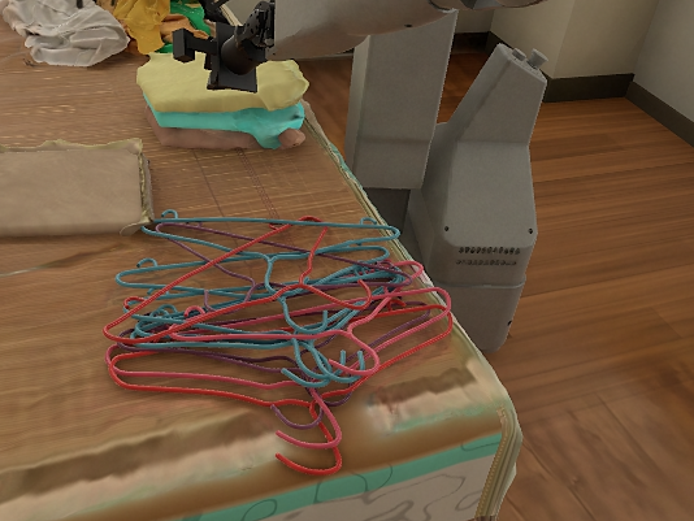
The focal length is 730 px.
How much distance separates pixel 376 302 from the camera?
107.8 centimetres

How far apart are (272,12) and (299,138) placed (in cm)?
37.2

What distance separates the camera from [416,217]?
1674mm

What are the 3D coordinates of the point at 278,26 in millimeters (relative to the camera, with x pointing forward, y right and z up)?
(1011, -92, 317)

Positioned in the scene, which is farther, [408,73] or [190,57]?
[408,73]

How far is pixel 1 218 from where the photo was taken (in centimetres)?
112.8

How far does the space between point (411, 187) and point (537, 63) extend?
35.9cm

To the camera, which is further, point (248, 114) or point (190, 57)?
point (248, 114)

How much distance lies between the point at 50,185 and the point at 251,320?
1.455 feet

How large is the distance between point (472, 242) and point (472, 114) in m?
0.268

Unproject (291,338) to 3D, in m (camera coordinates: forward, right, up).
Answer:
(0.956, -0.072, -0.102)

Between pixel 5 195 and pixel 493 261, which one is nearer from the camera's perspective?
pixel 5 195

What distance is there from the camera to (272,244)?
3.768ft

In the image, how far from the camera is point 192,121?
137.4 centimetres

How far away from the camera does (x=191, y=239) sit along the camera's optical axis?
3.672 feet

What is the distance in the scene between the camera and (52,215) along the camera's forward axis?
3.757 feet

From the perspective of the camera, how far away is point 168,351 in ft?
3.120
